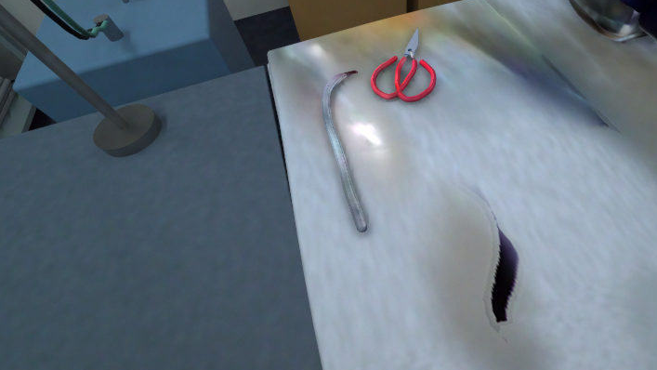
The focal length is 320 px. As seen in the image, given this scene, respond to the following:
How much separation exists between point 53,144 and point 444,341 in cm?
63.2

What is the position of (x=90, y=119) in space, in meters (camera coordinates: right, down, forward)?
(-0.376, -0.105, 0.574)

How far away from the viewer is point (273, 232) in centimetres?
38.6

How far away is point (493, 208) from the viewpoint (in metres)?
0.33

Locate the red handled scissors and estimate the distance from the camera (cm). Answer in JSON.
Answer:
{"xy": [412, 44], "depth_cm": 49.8}

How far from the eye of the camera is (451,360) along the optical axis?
0.878 ft

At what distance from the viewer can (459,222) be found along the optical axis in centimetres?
33.2

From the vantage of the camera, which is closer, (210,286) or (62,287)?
(210,286)

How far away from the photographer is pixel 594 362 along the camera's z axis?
0.24m

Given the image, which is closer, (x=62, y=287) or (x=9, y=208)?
(x=62, y=287)

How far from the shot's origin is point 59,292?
408 mm

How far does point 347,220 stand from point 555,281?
223 millimetres

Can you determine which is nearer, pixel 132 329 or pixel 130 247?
pixel 132 329

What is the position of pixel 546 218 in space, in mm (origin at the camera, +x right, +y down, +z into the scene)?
(239, 37, 311)

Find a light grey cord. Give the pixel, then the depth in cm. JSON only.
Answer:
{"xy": [349, 195], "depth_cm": 36.8}

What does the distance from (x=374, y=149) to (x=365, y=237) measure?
0.409 feet

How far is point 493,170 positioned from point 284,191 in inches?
10.26

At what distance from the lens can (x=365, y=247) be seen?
13.49 inches

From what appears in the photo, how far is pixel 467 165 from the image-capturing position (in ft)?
1.21
